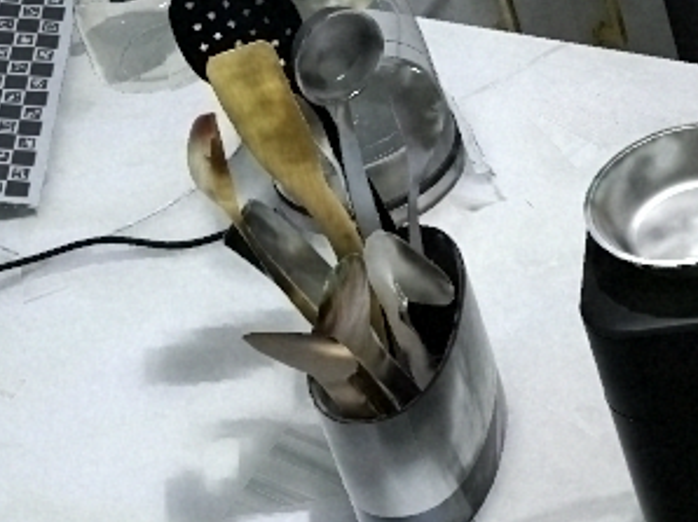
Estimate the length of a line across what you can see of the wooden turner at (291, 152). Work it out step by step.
Real size: about 4.2 cm
Edges: (262, 166), (315, 142)
Apparent size = sqrt((315 - 262)^2 + (166 - 142)^2) = 58 px
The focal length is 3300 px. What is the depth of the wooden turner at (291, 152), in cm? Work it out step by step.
Distance from the camera = focal length * real size / apparent size = 3300 * 4.2 / 58 = 239.0 cm
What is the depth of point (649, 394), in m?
2.117
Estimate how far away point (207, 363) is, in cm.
257.1
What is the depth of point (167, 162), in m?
2.770
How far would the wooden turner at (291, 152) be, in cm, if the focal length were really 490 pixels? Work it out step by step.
Distance from the camera = focal length * real size / apparent size = 490 * 4.2 / 58 = 35.5 cm
